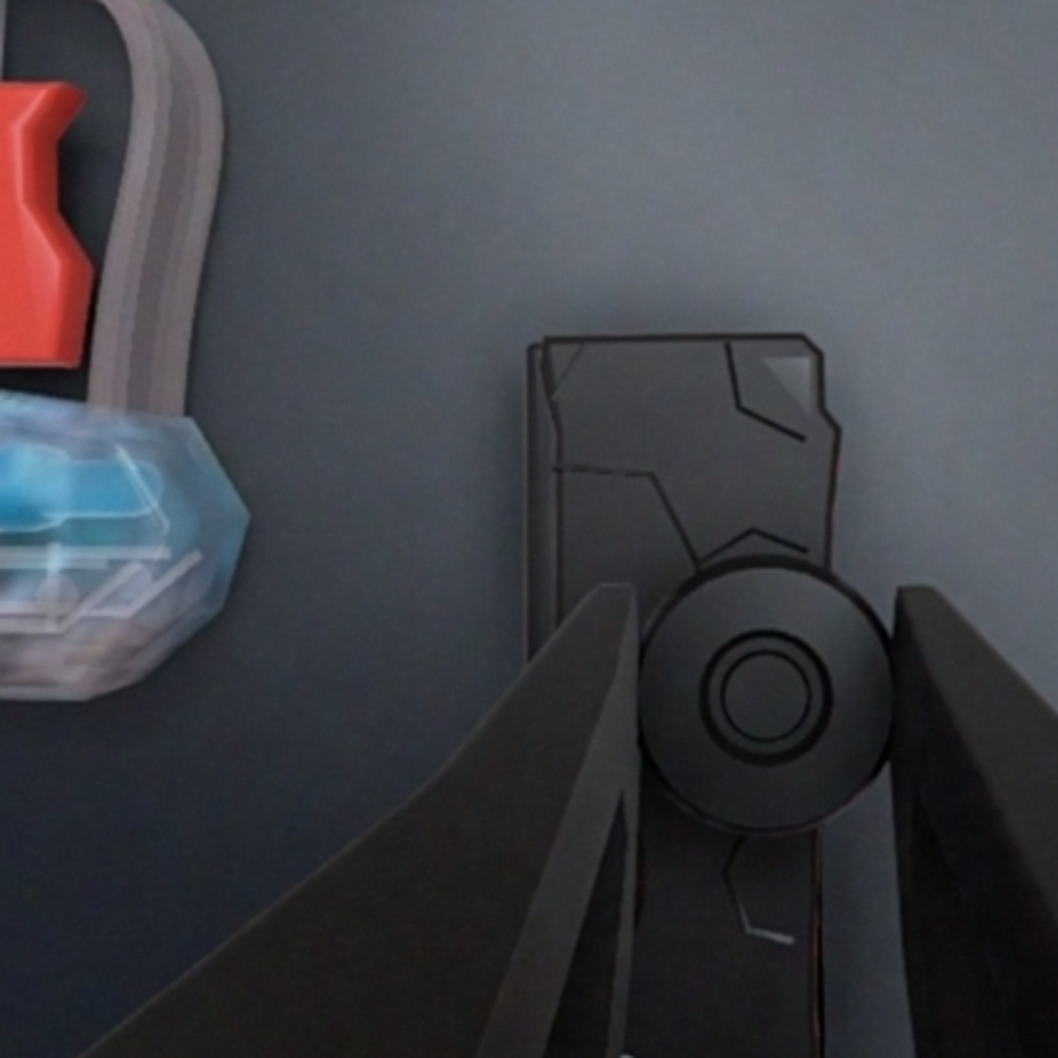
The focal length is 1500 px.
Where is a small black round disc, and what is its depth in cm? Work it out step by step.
Location: (778, 701)
Edges: (764, 554), (764, 836)
Apparent size = 836 - 554 = 282 px
Real size ≈ 2.0 cm
Depth = focal length * real size / apparent size = 1500 * 2.0 / 282 = 10.6 cm
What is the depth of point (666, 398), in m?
0.136
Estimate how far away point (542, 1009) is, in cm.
6.8
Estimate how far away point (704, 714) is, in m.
0.110
